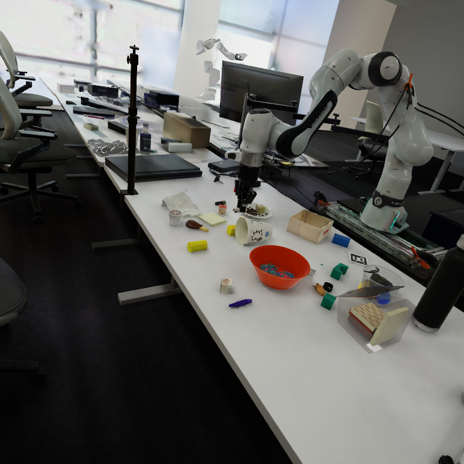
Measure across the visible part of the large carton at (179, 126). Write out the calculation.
Physical span ≈ 33.7 cm
Edge pixels: (163, 120), (209, 139)
Span in the image = sqrt((209 - 163)^2 + (139 - 120)^2) = 50 px
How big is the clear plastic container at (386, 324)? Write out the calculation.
Physical span ≈ 17.1 cm
Edge pixels: (343, 328), (410, 301)
Span in the image = sqrt((410 - 343)^2 + (328 - 301)^2) = 72 px
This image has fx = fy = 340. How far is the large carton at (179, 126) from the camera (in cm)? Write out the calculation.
Distance from the camera = focal length * physical span / span in the image = 340 * 33.7 / 50 = 229.2 cm
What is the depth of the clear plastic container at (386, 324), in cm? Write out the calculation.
Distance from the camera = focal length * physical span / span in the image = 340 * 17.1 / 72 = 80.8 cm
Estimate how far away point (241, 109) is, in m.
2.127
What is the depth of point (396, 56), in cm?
106.7
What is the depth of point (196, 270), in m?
0.971
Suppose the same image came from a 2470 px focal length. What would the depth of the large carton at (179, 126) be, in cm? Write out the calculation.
Distance from the camera = focal length * physical span / span in the image = 2470 * 33.7 / 50 = 1664.8 cm
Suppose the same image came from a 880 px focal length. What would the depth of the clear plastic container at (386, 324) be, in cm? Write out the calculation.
Distance from the camera = focal length * physical span / span in the image = 880 * 17.1 / 72 = 209.0 cm
